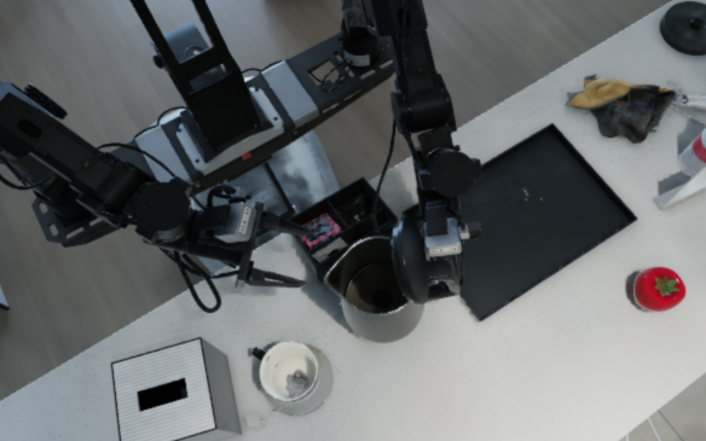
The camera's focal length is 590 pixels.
Please compare the spot at (491, 190) and the spot at (430, 175) and say which is nearer to the camera. Reply in plain English.
It's the spot at (430, 175).
Please compare the spot at (131, 325) and the spot at (87, 103) and say which is nearer to the camera. Reply in plain English.
It's the spot at (131, 325).
Please compare the spot at (111, 111) and the spot at (171, 423) and say which is nearer to the camera. Reply in plain English.
It's the spot at (171, 423).
Find out if the spot at (227, 92) is farther than 50 centimeters from the camera
Yep
Distance between the spot at (171, 423) and the spot at (430, 175) please
Reply in plain English.
Around 48.7 centimeters, point to point.
